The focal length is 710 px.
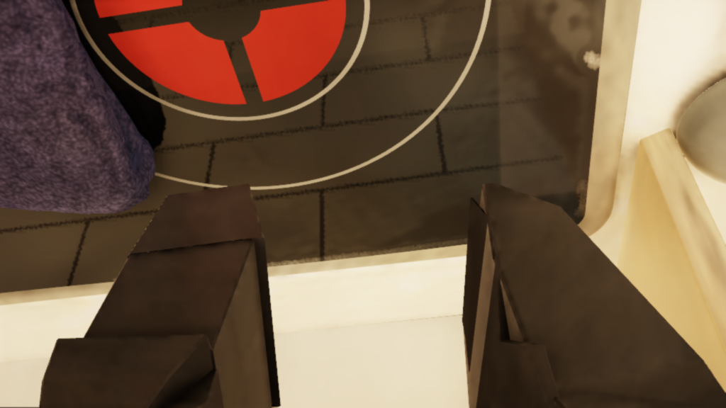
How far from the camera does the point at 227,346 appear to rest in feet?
0.21

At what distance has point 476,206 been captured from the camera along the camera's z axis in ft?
0.26

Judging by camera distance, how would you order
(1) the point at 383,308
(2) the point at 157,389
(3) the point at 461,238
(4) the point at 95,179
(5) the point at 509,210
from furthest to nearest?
(1) the point at 383,308, (3) the point at 461,238, (4) the point at 95,179, (5) the point at 509,210, (2) the point at 157,389

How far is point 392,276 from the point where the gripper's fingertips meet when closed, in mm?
128

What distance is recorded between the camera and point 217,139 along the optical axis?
0.552 feet

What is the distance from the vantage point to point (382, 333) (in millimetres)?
235

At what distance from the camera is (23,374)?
0.25 metres

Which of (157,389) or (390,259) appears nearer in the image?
(157,389)

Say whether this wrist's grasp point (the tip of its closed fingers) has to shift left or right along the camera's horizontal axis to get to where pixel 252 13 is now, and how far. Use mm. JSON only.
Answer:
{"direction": "left", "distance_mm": 22}

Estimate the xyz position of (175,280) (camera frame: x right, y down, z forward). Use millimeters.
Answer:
(-18, 7, 68)

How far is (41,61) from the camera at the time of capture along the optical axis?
13.4 cm

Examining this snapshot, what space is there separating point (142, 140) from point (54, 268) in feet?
0.21

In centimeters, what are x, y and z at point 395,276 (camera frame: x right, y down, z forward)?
(1.0, 2.2, 21.8)

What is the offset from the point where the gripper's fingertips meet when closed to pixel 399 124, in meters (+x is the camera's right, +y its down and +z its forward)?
(0.009, -0.025, 0.075)

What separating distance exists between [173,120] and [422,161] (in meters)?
0.06

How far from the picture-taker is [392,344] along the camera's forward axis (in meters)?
0.23

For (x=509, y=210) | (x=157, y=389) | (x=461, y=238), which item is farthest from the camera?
(x=461, y=238)

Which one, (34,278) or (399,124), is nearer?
(399,124)

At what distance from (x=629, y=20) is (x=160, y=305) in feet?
0.39

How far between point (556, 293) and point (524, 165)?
0.12m

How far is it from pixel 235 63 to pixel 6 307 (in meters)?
0.13

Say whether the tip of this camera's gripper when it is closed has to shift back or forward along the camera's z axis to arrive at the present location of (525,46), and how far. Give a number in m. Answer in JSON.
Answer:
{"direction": "forward", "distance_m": 0.060}

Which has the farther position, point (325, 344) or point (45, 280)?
point (325, 344)

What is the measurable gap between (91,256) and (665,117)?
15.7cm

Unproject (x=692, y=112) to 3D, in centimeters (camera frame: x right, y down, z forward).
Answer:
(7.6, -2.1, 16.3)

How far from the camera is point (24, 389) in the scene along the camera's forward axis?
24.2cm

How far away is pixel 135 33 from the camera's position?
0.478 feet
